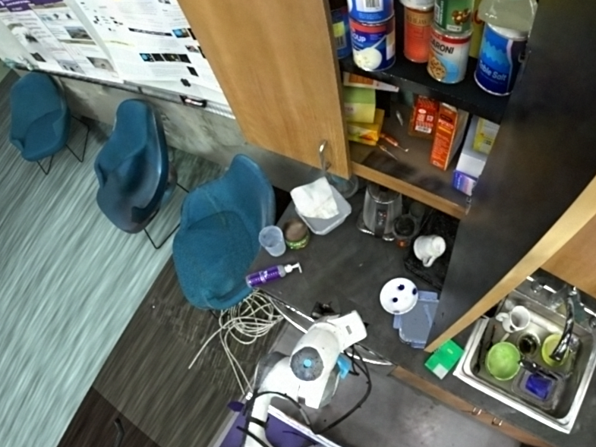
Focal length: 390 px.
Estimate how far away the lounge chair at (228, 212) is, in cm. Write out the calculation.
Actual size ≈ 83.9 cm
Edges: (199, 307), (246, 155)
Size in the image = √((246 - 199)² + (307 - 155)²) = 159 px
Depth = focal length · actual size / size in the image = 390 · 83.9 / 159 = 205.8 cm
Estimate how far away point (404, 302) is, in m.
1.32
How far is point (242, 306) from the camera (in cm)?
243.3
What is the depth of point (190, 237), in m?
2.22
